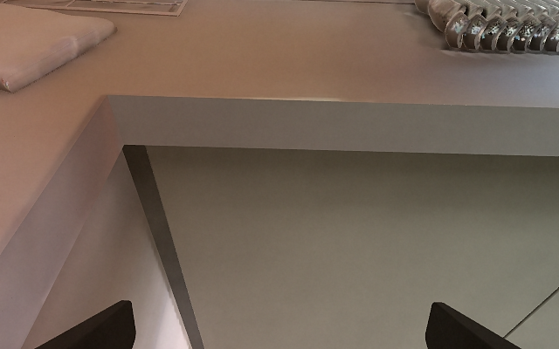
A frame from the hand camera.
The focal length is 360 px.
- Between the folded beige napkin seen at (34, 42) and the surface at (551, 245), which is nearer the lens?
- The folded beige napkin seen at (34, 42).
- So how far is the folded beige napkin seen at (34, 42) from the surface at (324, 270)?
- 14 inches.
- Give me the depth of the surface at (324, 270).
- 17 inches.
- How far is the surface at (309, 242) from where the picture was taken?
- 15 inches.
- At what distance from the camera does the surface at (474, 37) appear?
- 11 inches.
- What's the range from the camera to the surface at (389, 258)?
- 16 inches.
